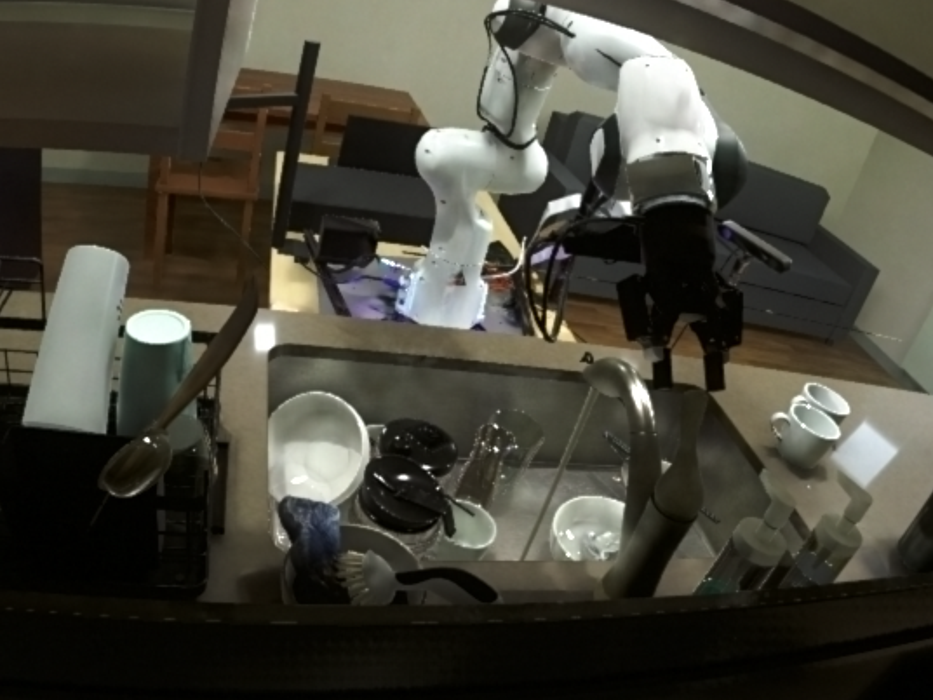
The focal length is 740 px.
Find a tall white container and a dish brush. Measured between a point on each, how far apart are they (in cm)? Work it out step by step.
Tall white container: at (84, 295), depth ~ 63.8 cm
Dish brush: at (453, 584), depth ~ 63.3 cm
Gap in the image plane ~ 45.0 cm
Depth gap = 63.8 - 63.3 = 0.5 cm
Distance = sqrt(gap in the image plane**2 + depth gap**2) = sqrt(45.0**2 + 0.5**2) = 45.0 cm
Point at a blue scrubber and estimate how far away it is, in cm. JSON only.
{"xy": [317, 566], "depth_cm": 60.7}
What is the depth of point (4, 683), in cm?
48.1
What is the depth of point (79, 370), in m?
0.626
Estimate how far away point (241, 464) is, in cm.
77.4
